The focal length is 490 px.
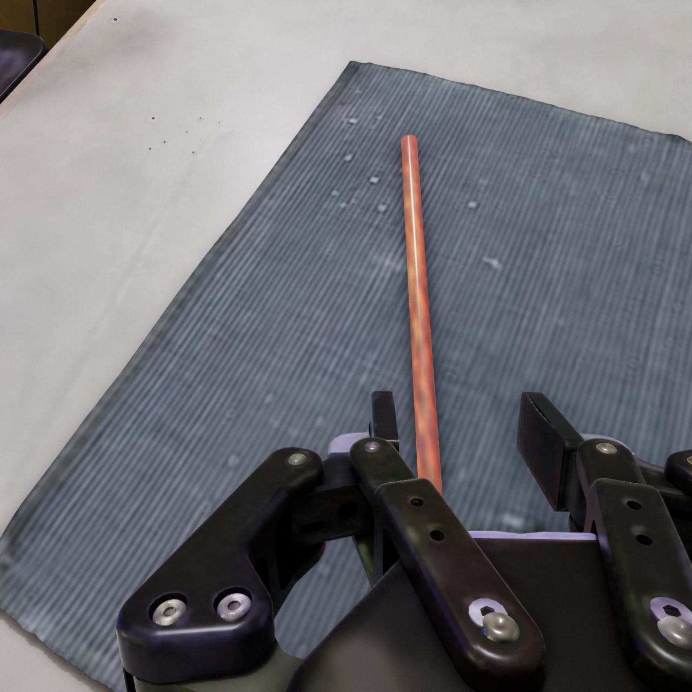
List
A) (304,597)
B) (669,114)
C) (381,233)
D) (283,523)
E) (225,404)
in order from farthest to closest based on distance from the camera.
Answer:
(669,114) > (381,233) > (225,404) > (304,597) > (283,523)

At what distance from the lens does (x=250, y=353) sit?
0.22m

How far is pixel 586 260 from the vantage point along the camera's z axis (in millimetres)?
232

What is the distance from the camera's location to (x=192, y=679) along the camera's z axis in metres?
0.07

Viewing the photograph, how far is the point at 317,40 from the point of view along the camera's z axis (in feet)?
1.07

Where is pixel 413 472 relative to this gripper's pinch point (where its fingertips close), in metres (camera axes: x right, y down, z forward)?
(-0.012, 0.025, 0.020)

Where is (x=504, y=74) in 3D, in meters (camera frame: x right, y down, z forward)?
(0.097, -0.166, 0.301)

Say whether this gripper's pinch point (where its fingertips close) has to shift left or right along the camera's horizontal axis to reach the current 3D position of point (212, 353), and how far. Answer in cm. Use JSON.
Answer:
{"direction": "left", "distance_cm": 9.7}

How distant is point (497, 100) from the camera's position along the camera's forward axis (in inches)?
11.28

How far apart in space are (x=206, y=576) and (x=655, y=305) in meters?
0.22

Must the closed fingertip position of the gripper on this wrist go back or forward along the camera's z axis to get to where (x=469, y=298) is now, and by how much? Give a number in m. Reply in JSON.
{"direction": "forward", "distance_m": 0.055}

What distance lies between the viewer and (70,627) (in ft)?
0.56

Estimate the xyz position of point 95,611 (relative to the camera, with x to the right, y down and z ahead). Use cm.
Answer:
(-8.8, 9.3, 17.3)

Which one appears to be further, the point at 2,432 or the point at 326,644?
the point at 2,432

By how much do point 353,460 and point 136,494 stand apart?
0.372ft

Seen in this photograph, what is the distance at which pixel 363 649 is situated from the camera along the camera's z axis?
72 mm

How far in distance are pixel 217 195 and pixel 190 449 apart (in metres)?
0.14

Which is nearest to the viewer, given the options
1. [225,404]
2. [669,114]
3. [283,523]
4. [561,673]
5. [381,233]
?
[561,673]

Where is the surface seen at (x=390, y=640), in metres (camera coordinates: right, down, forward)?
(0.007, 0.044, 0.073)

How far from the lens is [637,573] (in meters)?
0.08

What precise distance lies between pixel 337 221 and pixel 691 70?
24.0 centimetres

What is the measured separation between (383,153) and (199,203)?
0.10 metres

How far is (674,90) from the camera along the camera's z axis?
0.945 feet

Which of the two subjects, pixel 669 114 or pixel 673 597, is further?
pixel 669 114

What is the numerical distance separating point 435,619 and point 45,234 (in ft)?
0.89

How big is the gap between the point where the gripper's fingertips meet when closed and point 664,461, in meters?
0.09
